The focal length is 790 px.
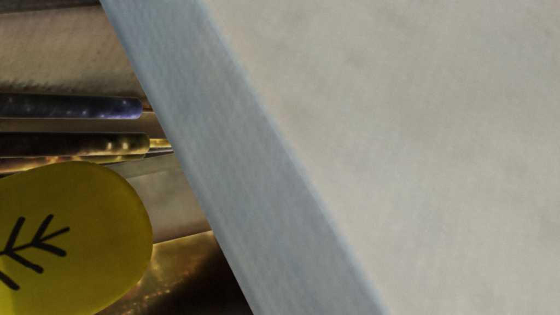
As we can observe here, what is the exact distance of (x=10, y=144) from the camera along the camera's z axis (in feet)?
0.79

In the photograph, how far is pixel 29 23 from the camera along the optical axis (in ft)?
0.77

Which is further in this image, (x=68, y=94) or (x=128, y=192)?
(x=68, y=94)

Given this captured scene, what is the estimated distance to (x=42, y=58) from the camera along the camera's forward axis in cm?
24.6

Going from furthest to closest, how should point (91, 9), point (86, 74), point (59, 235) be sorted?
point (86, 74), point (91, 9), point (59, 235)

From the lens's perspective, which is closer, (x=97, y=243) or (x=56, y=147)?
(x=97, y=243)

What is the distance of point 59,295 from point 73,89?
0.08 m

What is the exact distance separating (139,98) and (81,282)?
0.09 m

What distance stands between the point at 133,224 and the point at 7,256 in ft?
0.11

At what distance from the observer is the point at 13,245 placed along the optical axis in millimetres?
208

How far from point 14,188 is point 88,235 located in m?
0.03

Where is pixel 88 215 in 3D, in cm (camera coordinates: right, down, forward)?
(-5.3, 1.6, 21.7)

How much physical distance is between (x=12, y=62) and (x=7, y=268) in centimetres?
7.0

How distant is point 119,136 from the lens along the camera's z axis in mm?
266

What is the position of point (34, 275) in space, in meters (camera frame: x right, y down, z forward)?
(-0.063, 0.031, 0.204)

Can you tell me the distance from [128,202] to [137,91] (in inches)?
2.64

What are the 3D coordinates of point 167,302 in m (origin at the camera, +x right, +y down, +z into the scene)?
(-0.037, 0.048, 0.260)

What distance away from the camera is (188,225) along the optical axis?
290mm

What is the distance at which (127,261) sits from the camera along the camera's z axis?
211mm

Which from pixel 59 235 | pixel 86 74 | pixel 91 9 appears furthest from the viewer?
pixel 86 74

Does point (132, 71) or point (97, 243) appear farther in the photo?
point (132, 71)

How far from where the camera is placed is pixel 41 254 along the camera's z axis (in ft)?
0.68

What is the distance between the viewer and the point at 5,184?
220mm
